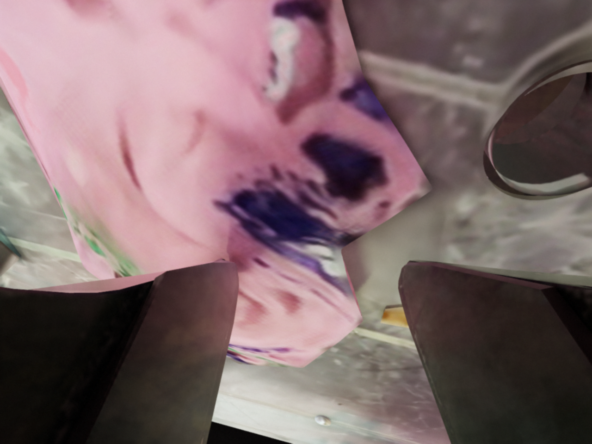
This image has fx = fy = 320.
Left or right of the claw is the spot at (180, 34)? Answer: The spot at (180, 34) is positioned to the gripper's left.
What's the camera's distance to the spot at (180, 34)? Answer: Measured from the camera, the spot at (180, 34) is 8.2 cm away.
distance from camera to the spot at (122, 61)? Answer: The distance between the camera and the spot at (122, 61) comes out to 8.4 cm.
The spot at (271, 44) is how far from the camera? Answer: The distance between the lens and the spot at (271, 44) is 8.2 cm.
Is the spot at (271, 44) on the gripper's line, within 3 cm? Answer: no
